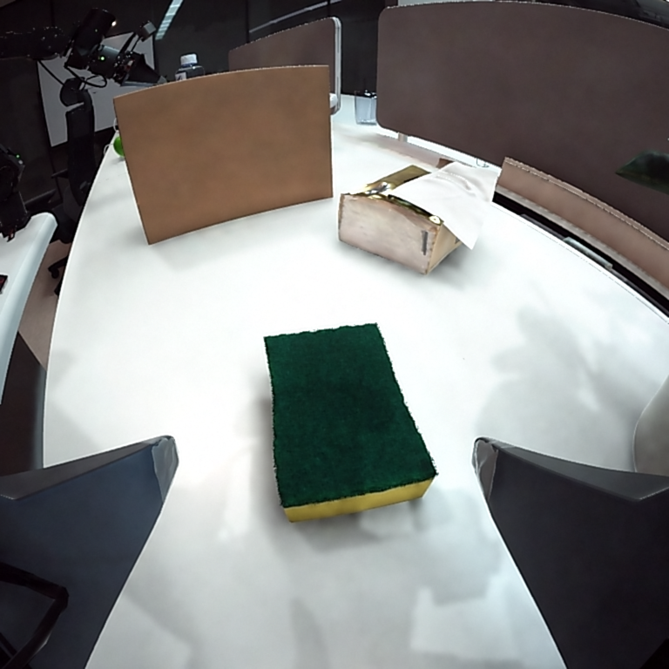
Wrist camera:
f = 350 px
Query: Could you work out the full three-part move from my fingertips to the tissue pack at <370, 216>? Report lengths in centimeters.
Result: 3.5 cm to the right, then 11.3 cm up, then 22.7 cm forward
Query: Could you work out the full three-part move from my fingertips to the brown box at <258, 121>? Report lengths in centimeters.
Result: 8.0 cm to the left, then 23.4 cm up, then 26.4 cm forward
Query: Could you work out the full three-part move from my fingertips to the surface at <255, 249>? Report lengths in centimeters.
Result: 7.6 cm to the left, then 8.7 cm up, then 25.4 cm forward
Query: Could you work out the full three-part move from my fingertips to the surface at <471, 516>? Report lengths in centimeters.
Result: 7.1 cm to the right, then 6.3 cm down, then 5.0 cm forward
Query: Could you work out the full three-part move from my fingertips to the surface at <266, 237>? Report lengths in centimeters.
Result: 6.8 cm to the left, then 10.2 cm up, then 27.4 cm forward
